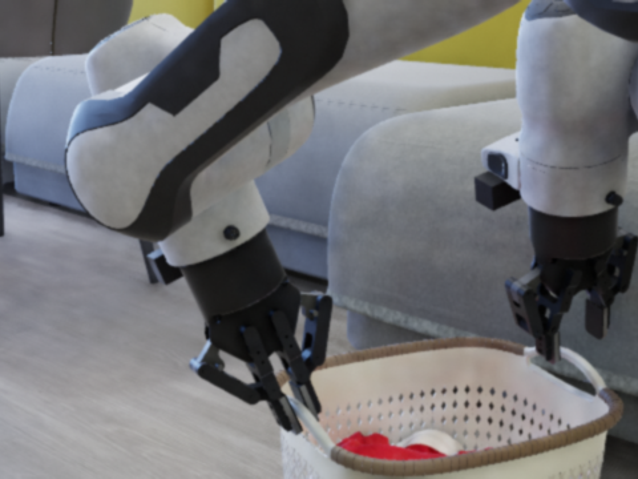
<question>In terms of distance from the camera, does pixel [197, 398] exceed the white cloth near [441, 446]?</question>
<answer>Yes.</answer>
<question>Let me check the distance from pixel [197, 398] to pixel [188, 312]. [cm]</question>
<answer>33.8</answer>
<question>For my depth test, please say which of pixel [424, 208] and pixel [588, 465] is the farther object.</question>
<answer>pixel [424, 208]</answer>
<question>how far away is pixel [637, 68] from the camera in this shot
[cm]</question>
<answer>75.1</answer>
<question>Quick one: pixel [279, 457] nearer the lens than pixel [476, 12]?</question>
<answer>No.</answer>
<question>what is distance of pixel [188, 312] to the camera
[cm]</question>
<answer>154.3</answer>
